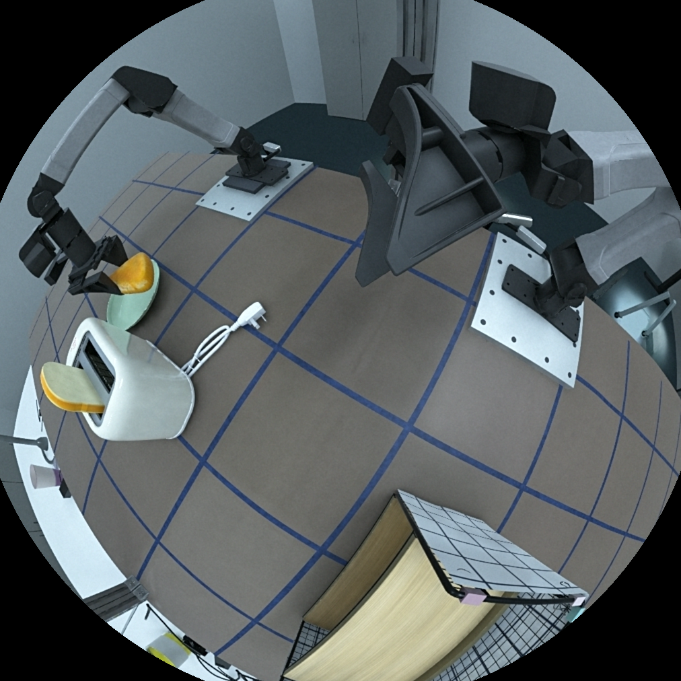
Looking at the golden triangular pastry located at (140, 270) and the white toaster located at (136, 368), what sits nearer the lens is the white toaster.
Between the white power plug located at (256, 309) and the bread slice located at (57, 376), the one more in the foreground is the bread slice.
Given pixel (240, 564) and pixel (470, 217), the farther one from the lens is pixel (240, 564).
Looking through the camera, pixel (247, 504) is about 12.6in away.
Going straight from the white power plug located at (256, 309) to the white toaster located at (136, 368) covers 8.5in.
The nearer to the camera, of pixel (624, 344) and pixel (237, 592), is pixel (237, 592).
As the crow flies, the golden triangular pastry located at (140, 270) to the bread slice located at (57, 376) is 9.2in.
